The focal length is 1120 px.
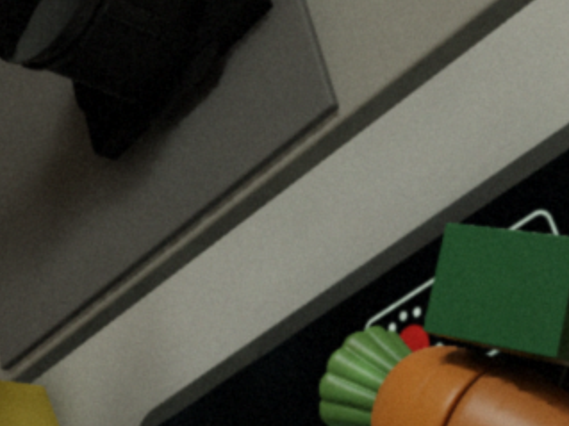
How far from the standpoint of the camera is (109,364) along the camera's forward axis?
1.334 ft

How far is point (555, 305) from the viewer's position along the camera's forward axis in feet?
0.755

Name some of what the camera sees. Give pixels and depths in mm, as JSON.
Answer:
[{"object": "toy carrot", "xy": [505, 423], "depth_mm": 237}, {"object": "green block", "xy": [560, 321], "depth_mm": 228}]

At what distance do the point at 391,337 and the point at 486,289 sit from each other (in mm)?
46

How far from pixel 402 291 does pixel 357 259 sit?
0.025m

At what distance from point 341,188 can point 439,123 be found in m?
0.040

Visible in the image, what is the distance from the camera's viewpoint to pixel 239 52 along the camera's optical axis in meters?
0.585

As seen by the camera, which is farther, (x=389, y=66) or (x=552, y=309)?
(x=389, y=66)

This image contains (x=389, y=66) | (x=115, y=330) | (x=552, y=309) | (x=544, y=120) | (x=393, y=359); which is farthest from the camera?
(x=389, y=66)

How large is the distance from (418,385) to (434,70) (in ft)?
0.918

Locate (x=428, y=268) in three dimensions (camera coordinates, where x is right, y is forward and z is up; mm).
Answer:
(40, 307, -15)

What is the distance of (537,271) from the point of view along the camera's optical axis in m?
0.235

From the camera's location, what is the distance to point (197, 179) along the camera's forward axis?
0.585 m

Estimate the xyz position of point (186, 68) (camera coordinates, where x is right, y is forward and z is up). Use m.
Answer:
(-0.051, 0.594, 0.075)

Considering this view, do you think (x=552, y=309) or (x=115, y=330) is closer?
(x=552, y=309)

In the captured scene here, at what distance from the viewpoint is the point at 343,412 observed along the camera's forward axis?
27.6cm

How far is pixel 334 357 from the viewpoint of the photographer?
0.910 feet

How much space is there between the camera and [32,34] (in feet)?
1.860
